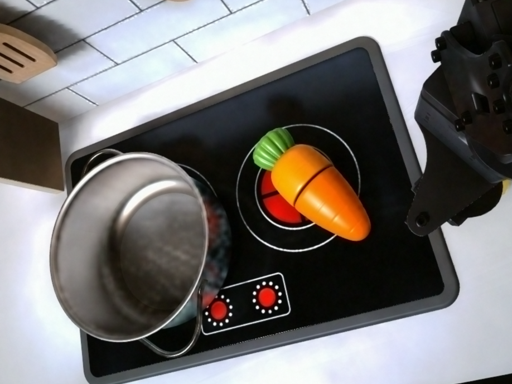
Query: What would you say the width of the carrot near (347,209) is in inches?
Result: 1.2 inches
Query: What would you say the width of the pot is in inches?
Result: 4.9 inches
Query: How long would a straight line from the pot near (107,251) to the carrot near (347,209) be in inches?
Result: 7.7 inches
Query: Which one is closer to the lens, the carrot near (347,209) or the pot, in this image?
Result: the carrot
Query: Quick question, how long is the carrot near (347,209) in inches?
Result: 1.9 inches
